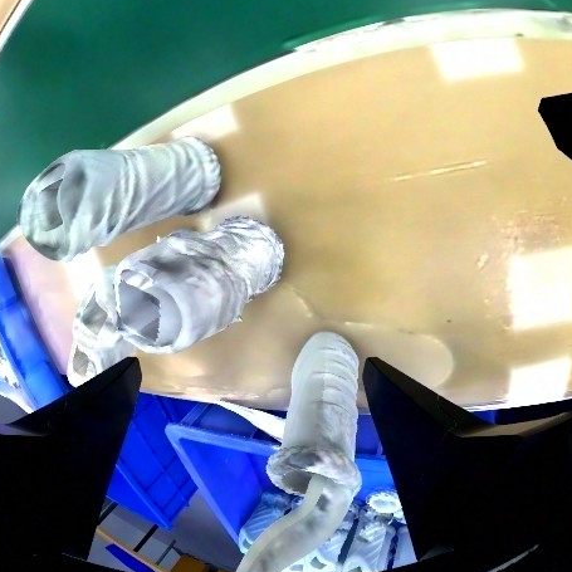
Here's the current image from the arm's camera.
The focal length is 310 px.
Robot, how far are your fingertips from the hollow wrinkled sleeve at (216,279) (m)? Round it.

~0.07 metres.

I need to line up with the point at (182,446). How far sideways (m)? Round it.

0.09 metres to the left.

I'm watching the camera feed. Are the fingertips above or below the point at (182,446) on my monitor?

Above.

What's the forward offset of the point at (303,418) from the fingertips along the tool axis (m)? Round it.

~0.05 metres.

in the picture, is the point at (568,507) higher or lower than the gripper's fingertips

Lower.

